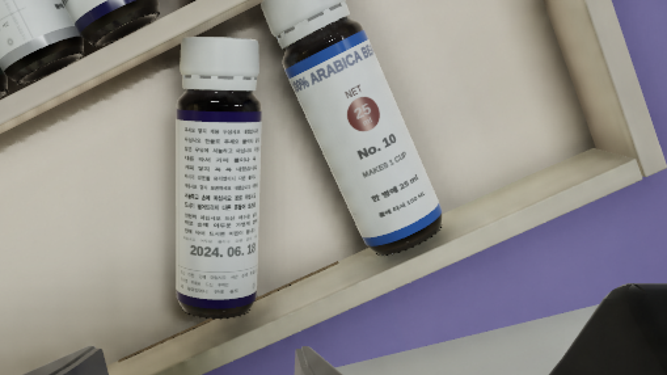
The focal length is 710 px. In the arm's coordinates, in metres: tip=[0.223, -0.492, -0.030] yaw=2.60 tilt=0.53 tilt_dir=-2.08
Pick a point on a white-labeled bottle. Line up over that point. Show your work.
White-labeled bottle: at (216, 262)
Spot straight below the gripper: (226, 269)
Error right in the image ≈ -0.002 m
Error up in the image ≈ 0.002 m
Image right, in the arm's axes = (cos(yaw), sin(yaw)) = (cos(2.60), sin(2.60)) = (-0.857, 0.516)
Image up, in the arm's axes = (-sin(yaw), cos(yaw)) = (-0.516, -0.857)
Move = error right * image right + error up * image up = -0.002 * (-0.857, 0.516) + 0.002 * (-0.516, -0.857) = (0.001, -0.003) m
Target = tip + move = (0.223, -0.492) + (0.001, -0.003) = (0.224, -0.495) m
Distance to move = sqrt(0.001^2 + (-0.003)^2) = 0.003 m
Lined up before moving (within 0.02 m)? 0.003 < 0.02, so yes
